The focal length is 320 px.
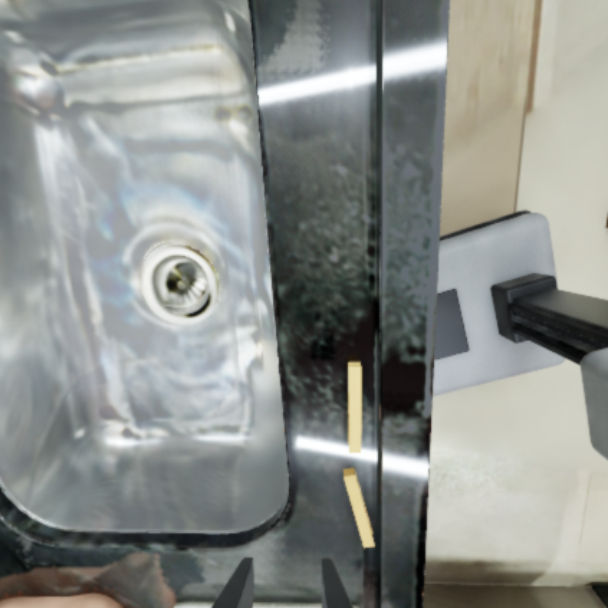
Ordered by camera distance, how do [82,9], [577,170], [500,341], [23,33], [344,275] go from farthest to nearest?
[577,170] > [500,341] > [23,33] > [82,9] > [344,275]

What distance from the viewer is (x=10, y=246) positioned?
0.378 m

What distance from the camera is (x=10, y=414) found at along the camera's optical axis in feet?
1.176

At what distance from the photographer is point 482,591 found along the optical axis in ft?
4.268

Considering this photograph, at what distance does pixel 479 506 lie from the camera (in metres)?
1.258

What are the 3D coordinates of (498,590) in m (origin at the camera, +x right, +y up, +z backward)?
(0.855, -1.274, -1.303)

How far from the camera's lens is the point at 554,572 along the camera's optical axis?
4.238 feet

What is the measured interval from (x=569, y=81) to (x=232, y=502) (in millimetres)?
1388

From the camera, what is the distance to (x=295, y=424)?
0.280 meters

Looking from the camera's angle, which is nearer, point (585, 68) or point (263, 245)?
point (263, 245)

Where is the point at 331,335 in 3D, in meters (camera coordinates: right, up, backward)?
(0.023, -0.030, -0.262)

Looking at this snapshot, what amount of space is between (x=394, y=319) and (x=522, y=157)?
110.0cm

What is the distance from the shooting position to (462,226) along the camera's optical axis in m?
1.069

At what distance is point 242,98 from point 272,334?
0.283 metres

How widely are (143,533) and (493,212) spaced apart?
1207 millimetres

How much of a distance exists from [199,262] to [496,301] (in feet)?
2.711

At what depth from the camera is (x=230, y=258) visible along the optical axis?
1.383 feet

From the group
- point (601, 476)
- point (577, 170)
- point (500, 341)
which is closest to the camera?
point (500, 341)

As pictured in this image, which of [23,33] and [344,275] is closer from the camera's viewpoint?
[344,275]

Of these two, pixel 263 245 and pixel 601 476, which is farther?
pixel 601 476

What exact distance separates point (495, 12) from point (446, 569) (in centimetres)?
206.0

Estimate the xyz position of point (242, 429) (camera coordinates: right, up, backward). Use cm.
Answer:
(-9.2, -19.2, -46.0)

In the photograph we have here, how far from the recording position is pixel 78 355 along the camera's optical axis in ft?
1.455
